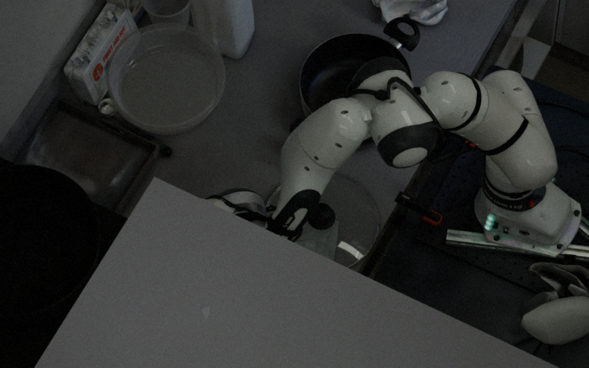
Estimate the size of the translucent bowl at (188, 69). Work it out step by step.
True size ≈ 26.1 cm
Edge pixels: (106, 75), (225, 75)
Size in the image = 225 - 106 = 119 px
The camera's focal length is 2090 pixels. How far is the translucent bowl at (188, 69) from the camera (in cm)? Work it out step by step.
Depth = focal length × true size / size in the image = 2090 × 26.1 / 119 = 458.4 cm
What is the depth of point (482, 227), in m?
4.359
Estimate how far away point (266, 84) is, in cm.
463.1
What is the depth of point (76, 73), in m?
4.519
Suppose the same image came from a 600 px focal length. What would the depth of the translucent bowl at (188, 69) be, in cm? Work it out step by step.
Depth = focal length × true size / size in the image = 600 × 26.1 / 119 = 131.6 cm
